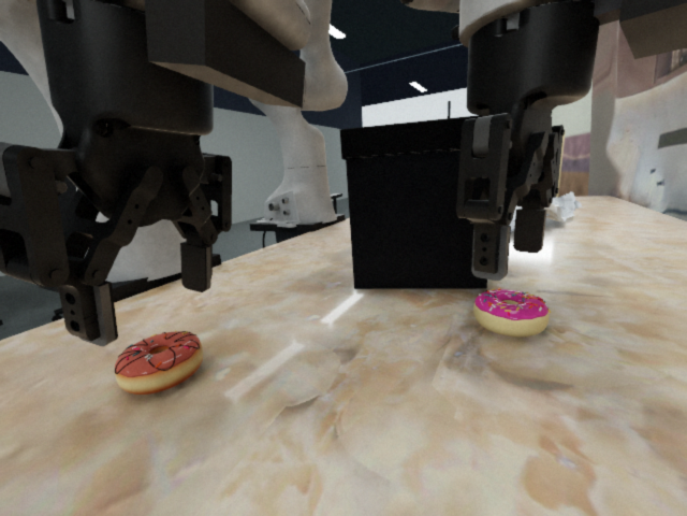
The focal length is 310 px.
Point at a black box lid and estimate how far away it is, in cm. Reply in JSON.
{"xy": [440, 140], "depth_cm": 30.2}
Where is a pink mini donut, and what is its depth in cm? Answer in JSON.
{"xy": [519, 317], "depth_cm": 23.4}
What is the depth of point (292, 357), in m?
0.239
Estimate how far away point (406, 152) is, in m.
0.310
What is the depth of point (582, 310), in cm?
27.8
